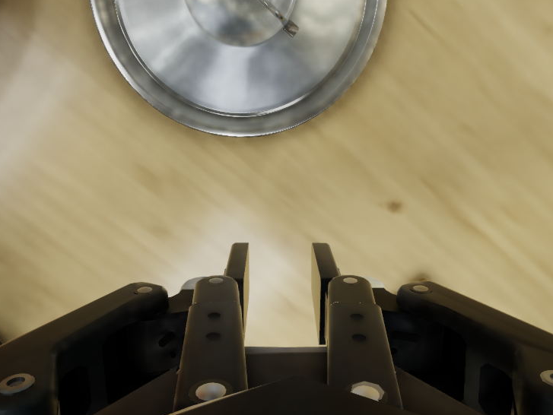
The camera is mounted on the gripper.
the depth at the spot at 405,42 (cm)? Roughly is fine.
21 centimeters
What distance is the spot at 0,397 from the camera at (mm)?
83 millimeters
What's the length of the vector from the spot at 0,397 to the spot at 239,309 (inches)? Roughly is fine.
2 inches
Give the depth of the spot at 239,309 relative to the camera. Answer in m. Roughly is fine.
0.11 meters
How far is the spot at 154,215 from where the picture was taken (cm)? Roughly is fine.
22 centimeters
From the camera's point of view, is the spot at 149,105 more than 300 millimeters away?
No
